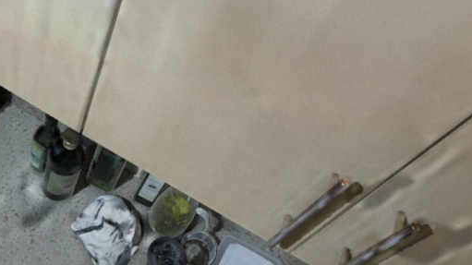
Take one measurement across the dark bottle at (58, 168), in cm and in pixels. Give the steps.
True size ≈ 7.5 cm
Endpoints: (46, 166), (79, 174)
Size in pixels = √((79 - 46)² + (174 - 166)²) = 34 px
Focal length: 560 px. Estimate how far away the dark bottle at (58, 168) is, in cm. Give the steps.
Distance = focal length × true size / size in pixels = 560 × 7.5 / 34 = 123.5 cm
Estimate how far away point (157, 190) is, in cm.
135.6
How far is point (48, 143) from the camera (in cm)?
128.0
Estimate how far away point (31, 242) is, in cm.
130.3
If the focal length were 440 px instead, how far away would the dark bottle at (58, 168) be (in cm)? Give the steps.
Distance = focal length × true size / size in pixels = 440 × 7.5 / 34 = 97.1 cm
